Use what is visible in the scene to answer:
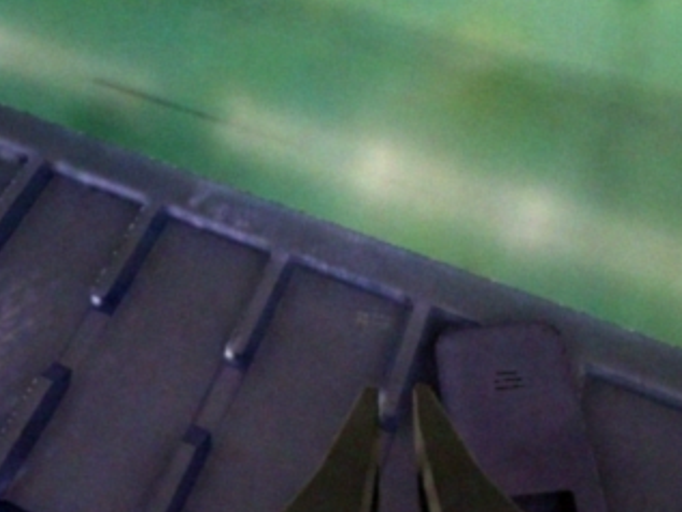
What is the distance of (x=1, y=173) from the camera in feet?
0.69

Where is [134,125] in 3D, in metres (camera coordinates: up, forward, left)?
(0.081, 0.291, 0.124)

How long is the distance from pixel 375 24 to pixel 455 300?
0.21 metres

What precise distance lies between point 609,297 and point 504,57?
161mm

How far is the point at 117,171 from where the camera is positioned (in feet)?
0.67

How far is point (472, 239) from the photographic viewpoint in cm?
24.6

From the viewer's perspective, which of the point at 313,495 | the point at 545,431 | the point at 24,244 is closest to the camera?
the point at 313,495

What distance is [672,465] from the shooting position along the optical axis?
165 millimetres

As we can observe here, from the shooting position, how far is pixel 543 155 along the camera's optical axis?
0.850ft

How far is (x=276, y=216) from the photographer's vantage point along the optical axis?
0.636 ft

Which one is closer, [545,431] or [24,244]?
[545,431]

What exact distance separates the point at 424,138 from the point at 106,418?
0.20 meters

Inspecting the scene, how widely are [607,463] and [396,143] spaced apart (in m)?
0.18

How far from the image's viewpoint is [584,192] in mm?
249

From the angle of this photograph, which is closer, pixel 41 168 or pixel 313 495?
pixel 313 495

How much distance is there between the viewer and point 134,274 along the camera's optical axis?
0.20 meters

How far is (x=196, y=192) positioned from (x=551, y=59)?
23.3 centimetres

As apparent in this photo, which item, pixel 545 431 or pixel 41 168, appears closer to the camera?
pixel 545 431

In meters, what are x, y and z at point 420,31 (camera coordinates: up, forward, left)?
(0.151, 0.299, -0.055)

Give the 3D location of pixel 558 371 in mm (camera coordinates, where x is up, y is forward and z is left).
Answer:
(-39, 164, -77)

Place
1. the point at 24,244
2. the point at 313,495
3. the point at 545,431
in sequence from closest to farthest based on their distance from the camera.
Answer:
the point at 313,495 < the point at 545,431 < the point at 24,244

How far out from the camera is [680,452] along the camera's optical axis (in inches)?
6.52

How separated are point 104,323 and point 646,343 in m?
0.20
